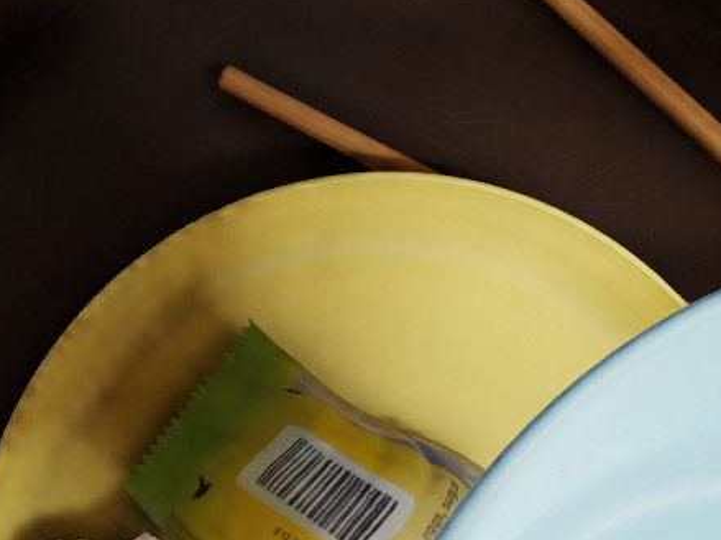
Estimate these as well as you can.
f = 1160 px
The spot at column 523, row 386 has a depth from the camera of 28 centimetres.
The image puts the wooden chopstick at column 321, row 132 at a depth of 28 centimetres.
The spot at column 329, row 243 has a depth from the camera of 28 centimetres.
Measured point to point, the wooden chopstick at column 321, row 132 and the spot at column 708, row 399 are 18 centimetres apart.
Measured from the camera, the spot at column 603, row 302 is 29 centimetres away.
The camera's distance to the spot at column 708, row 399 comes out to 12 centimetres.
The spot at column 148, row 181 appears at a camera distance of 28 centimetres.
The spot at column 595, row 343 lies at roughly 29 centimetres from the camera.
